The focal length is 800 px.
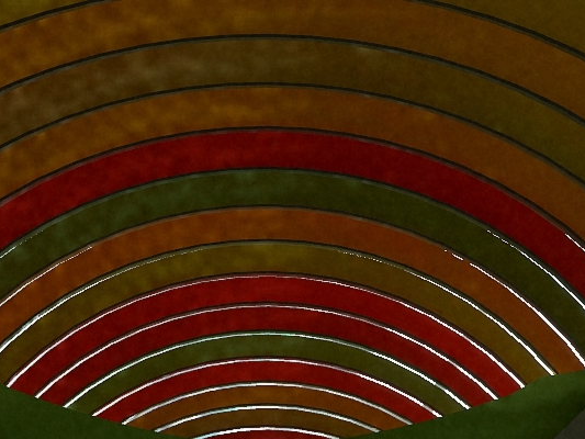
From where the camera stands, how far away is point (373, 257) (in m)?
0.123

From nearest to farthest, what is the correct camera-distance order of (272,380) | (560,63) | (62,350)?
(560,63), (62,350), (272,380)

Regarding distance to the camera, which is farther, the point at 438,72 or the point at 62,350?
the point at 62,350

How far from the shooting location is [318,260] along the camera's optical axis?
12.6 cm

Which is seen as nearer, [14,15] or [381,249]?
[14,15]

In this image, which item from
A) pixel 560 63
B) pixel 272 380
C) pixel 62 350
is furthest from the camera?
pixel 272 380

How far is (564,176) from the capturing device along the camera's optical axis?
0.307ft

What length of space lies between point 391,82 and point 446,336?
42 mm

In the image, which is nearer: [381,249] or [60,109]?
[60,109]

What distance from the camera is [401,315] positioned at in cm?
12.7

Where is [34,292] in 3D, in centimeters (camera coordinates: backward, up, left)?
(-10.8, -1.0, 3.5)

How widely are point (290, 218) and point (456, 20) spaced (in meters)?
0.041

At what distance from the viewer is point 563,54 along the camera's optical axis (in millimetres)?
86

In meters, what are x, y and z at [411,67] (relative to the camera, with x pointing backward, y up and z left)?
(-0.099, 0.019, -0.015)

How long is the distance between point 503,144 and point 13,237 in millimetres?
63

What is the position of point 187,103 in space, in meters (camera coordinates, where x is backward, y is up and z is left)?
(-0.105, 0.015, 0.014)

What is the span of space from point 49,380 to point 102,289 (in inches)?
0.69

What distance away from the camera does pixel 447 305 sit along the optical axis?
4.70 inches

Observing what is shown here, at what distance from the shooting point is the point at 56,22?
0.295 ft

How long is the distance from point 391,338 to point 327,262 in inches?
0.69

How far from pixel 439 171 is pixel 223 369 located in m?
0.059

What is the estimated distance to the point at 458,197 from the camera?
0.107 m

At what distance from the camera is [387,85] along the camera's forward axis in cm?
10.3
